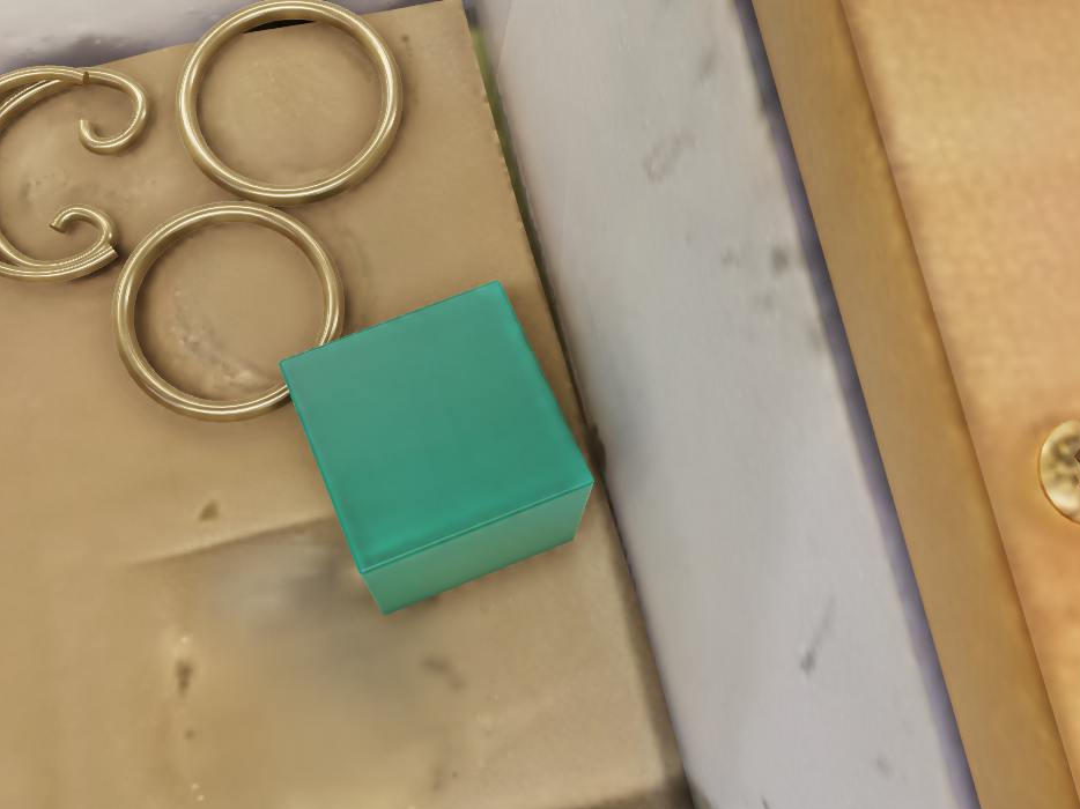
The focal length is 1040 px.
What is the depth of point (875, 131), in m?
0.070
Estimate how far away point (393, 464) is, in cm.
12.3
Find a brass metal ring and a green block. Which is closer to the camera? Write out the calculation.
Brass metal ring: at (186, 112), depth ≈ 16.3 cm
Green block: at (428, 468), depth ≈ 12.2 cm
Compare the depths: 12.2 < 16.3
Closer: green block
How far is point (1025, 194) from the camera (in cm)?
7.0
